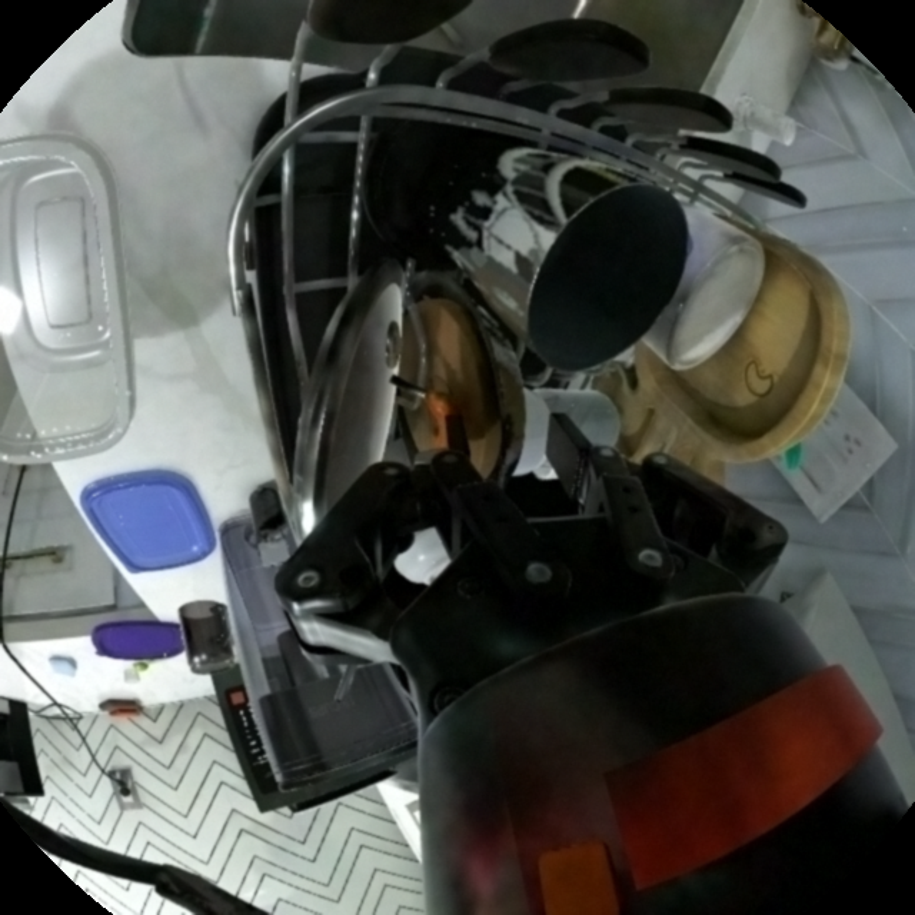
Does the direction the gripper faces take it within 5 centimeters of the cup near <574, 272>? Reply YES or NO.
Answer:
NO
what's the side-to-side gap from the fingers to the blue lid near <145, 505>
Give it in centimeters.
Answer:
29.1 centimeters to the left
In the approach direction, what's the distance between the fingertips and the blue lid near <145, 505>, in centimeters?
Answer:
9.1 centimeters
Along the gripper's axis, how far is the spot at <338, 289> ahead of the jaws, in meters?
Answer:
0.101 meters
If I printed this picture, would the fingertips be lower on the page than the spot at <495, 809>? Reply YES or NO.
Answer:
NO
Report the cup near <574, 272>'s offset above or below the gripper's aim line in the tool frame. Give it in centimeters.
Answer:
7.2 centimeters up
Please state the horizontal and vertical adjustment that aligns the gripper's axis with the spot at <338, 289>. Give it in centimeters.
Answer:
8.7 centimeters to the left, 6.0 centimeters up
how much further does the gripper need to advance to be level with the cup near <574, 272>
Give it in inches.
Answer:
0.4 inches
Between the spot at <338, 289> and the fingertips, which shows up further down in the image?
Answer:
the fingertips
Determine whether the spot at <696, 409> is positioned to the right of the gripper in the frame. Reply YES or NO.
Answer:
YES
